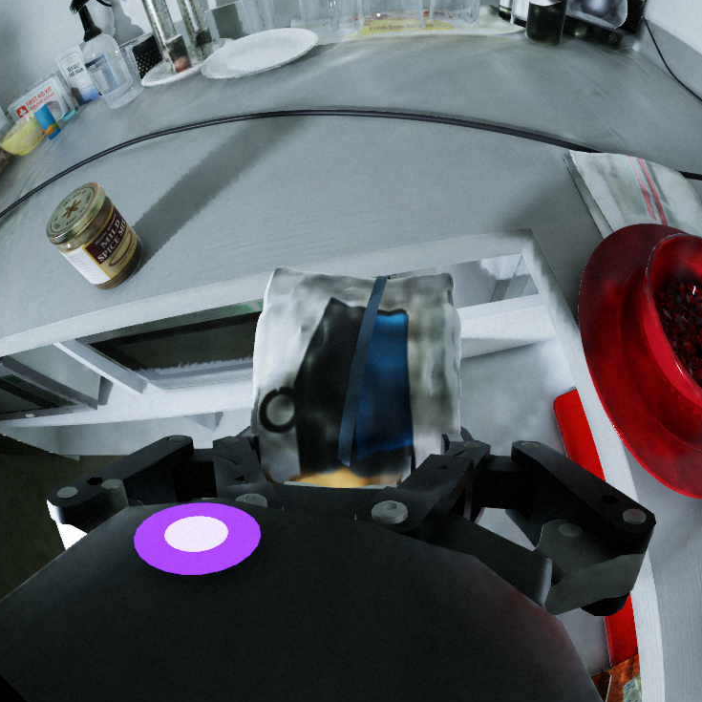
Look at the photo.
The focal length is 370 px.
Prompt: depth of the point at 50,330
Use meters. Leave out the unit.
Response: 0.336

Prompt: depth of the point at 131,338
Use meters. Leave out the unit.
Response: 0.496

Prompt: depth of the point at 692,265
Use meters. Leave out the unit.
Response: 0.214

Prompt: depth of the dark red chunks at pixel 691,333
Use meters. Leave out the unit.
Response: 0.205

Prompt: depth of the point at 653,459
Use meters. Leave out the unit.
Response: 0.180

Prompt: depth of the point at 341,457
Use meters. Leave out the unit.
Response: 0.126

